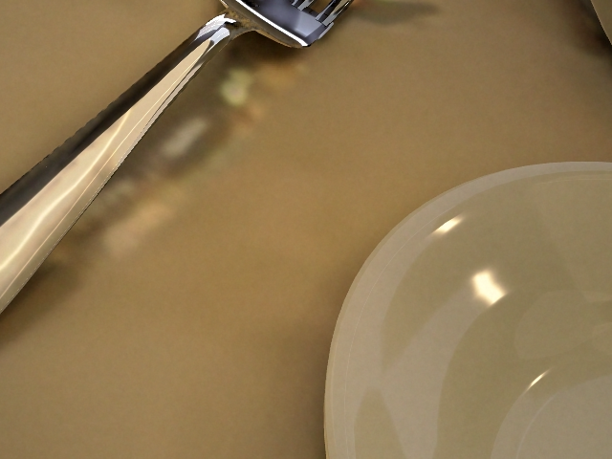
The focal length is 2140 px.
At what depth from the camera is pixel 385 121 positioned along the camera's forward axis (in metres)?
0.49

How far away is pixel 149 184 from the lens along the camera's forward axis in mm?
443

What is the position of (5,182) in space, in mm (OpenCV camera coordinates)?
(-60, -9, 427)

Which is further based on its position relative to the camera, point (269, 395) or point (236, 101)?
point (236, 101)

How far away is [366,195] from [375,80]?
0.04m

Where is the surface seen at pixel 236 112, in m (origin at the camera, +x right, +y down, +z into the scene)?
(-0.015, -0.026, 0.471)

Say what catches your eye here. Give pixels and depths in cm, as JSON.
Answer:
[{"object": "silver fork", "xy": [15, 233], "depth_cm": 40.8}]

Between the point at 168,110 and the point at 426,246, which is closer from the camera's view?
the point at 426,246

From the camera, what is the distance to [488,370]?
1.395 feet

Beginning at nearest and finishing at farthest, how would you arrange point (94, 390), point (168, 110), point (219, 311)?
1. point (94, 390)
2. point (219, 311)
3. point (168, 110)

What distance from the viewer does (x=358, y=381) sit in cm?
39.4

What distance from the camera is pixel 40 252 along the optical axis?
40.9cm

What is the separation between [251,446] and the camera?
0.40 m

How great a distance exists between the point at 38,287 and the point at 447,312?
0.265 feet

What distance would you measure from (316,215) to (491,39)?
0.10m

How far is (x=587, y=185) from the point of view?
46.5cm

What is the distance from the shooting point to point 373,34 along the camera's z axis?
51.2cm

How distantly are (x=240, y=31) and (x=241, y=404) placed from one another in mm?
94
